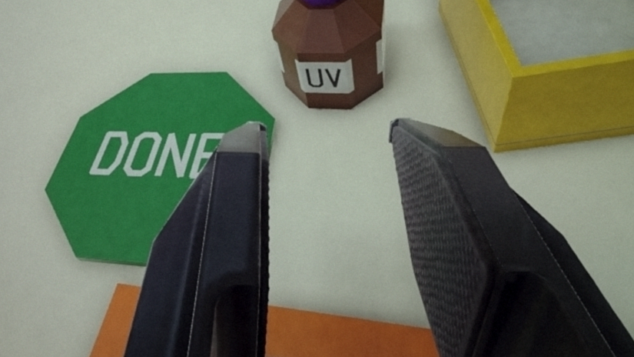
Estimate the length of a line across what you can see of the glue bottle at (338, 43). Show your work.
Actual size ≈ 4.4 cm
Endpoints: (275, 45), (385, 42)
Apparent size = √((385 − 275)² + (45 − 42)²) = 110 px
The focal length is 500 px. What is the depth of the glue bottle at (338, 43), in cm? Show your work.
Depth = focal length × actual size / apparent size = 500 × 4.4 / 110 = 20.0 cm
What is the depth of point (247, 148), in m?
0.078
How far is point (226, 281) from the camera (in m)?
0.054
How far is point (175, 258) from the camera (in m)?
0.065
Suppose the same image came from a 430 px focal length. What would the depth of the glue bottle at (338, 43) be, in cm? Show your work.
Depth = focal length × actual size / apparent size = 430 × 4.4 / 110 = 17.2 cm
